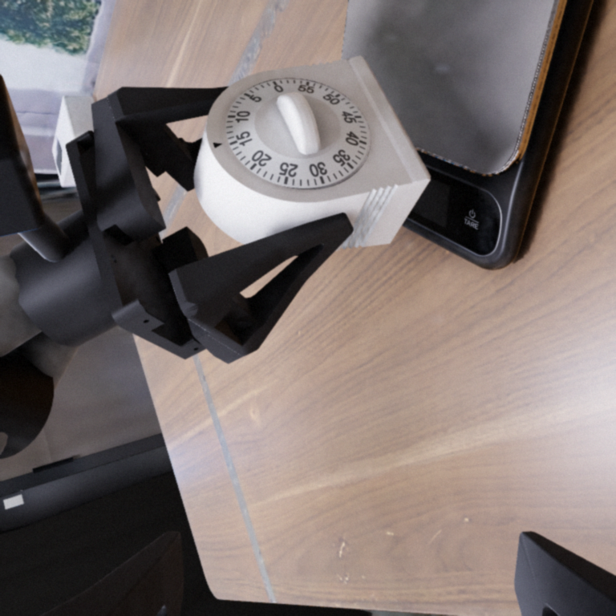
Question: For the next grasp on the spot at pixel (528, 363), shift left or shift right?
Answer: Right

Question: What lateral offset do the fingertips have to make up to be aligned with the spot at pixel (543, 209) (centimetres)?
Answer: Right by 11.2 centimetres

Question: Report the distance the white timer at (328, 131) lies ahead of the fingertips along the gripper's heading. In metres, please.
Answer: Approx. 0.164 metres

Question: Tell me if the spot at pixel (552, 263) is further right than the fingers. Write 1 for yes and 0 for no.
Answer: 1

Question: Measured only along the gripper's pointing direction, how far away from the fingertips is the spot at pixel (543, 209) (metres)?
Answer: Approx. 0.208 metres

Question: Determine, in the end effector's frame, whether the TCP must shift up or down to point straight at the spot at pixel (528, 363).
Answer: Down

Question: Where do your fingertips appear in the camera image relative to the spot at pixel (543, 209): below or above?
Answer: Below

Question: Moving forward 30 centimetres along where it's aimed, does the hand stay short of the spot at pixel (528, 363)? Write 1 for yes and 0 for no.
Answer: 0

